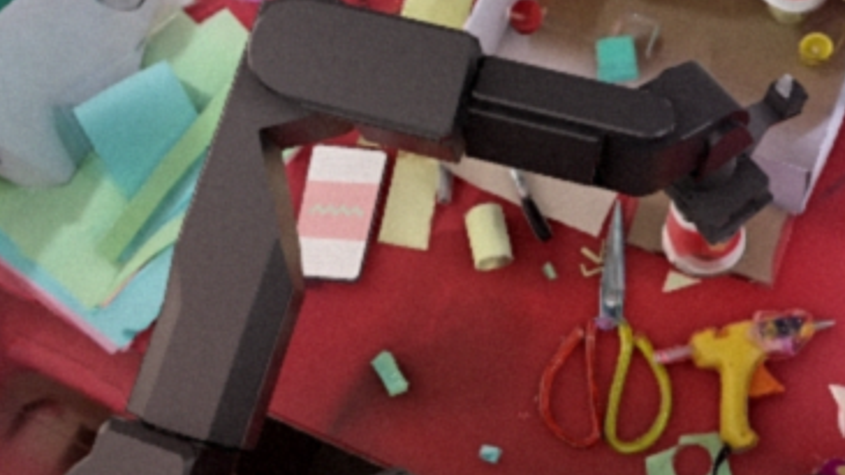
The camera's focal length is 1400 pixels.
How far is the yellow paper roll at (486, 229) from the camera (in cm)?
135.8
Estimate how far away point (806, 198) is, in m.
1.31
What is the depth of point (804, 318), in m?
1.24
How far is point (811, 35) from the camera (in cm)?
140.5
